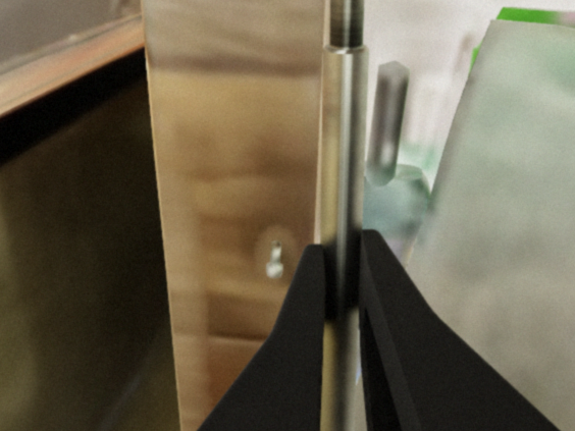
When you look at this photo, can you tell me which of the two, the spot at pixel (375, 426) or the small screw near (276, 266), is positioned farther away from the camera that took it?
The small screw near (276, 266) is the farther one.
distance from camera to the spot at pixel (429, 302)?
Roughly 18.3 cm from the viewpoint.
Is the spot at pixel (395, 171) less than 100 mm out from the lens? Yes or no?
No.
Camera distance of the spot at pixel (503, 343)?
Estimated at 17.9 cm.
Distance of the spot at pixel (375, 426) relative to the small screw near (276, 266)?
It's about 10.0 cm.
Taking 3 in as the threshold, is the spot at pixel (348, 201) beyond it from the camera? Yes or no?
Yes.
